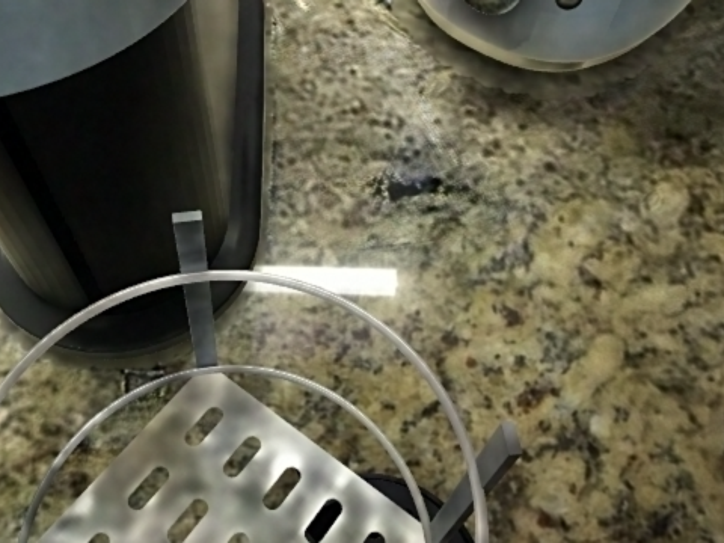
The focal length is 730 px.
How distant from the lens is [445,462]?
0.327 meters

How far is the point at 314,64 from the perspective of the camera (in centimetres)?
43.6

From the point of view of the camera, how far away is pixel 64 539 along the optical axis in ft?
0.711

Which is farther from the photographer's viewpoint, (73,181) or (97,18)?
(73,181)

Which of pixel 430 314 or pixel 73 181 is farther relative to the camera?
pixel 430 314

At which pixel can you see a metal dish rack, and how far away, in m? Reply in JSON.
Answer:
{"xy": [243, 496], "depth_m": 0.230}

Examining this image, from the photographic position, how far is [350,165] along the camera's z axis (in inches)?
15.81

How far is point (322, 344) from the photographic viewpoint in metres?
0.349

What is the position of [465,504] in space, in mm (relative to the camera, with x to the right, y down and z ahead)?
(27, 61, 190)

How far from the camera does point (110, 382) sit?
330 mm

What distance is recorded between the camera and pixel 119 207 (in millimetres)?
261

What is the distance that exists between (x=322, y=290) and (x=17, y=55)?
96mm

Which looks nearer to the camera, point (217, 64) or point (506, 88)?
point (217, 64)

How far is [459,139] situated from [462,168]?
20 mm

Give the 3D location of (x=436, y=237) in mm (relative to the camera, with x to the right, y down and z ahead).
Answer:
(39, -18, 384)

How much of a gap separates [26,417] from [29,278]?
0.063 metres

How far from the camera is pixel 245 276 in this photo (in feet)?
0.666

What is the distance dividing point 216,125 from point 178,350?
10.9cm
